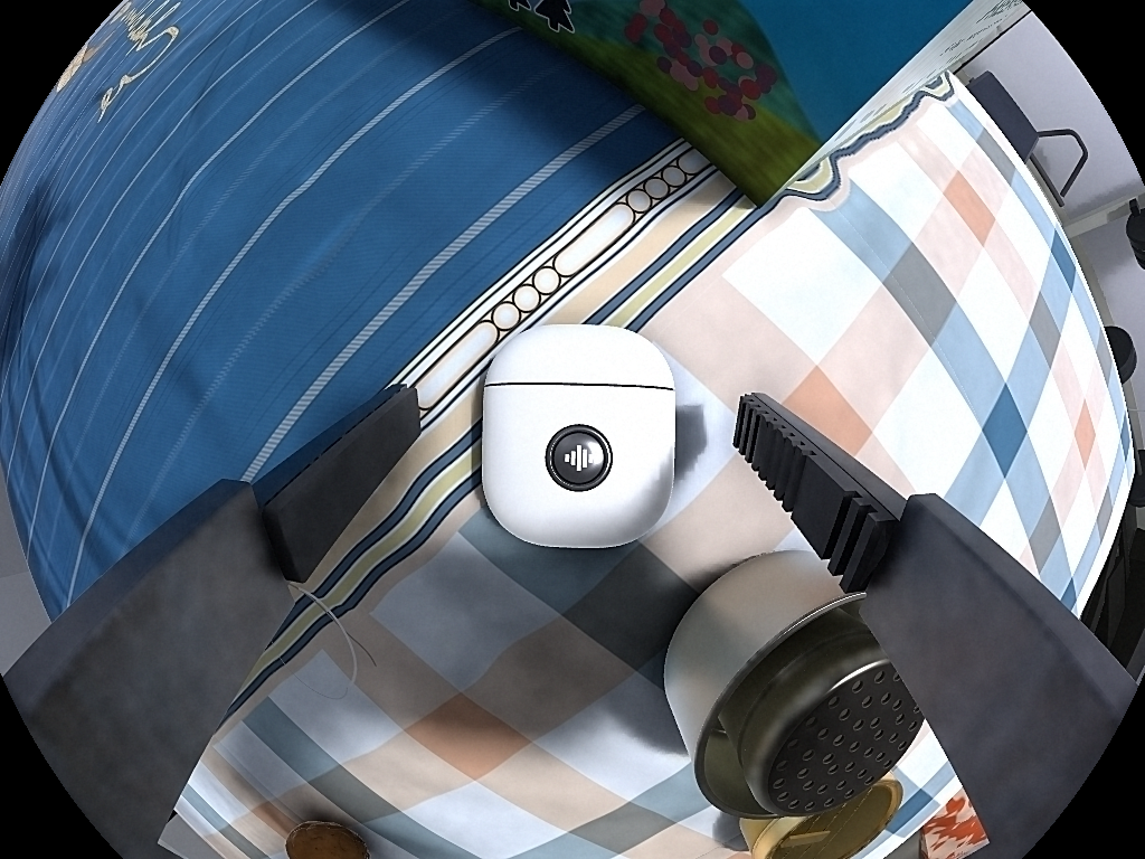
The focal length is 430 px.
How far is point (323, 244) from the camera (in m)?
0.117
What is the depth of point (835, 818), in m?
0.088
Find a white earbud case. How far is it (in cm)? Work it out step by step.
Position in the image: (562, 473)
Edges: (578, 324), (578, 547)
Size in the image = 547 - 324 = 223 px
Actual size: about 5.3 cm
Depth = focal length * actual size / size in the image = 430 * 5.3 / 223 = 10.2 cm
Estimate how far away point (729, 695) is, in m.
0.074
